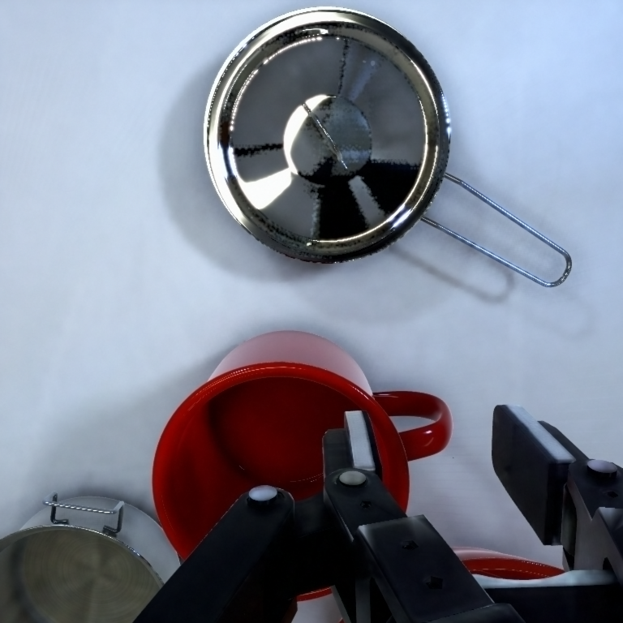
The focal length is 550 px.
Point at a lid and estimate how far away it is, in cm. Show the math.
Pixel: (362, 131)
Edge pixels: (328, 9), (328, 263)
Span in pixels = 263 - 9 = 254 px
Real span ≈ 9.9 cm
Distance = focal length × real span / span in pixels = 550 × 9.9 / 254 = 21.4 cm
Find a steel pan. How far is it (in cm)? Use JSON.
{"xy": [513, 218], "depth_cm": 23.1}
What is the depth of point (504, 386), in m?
0.270
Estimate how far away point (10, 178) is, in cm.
25.3
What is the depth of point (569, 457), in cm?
12.5
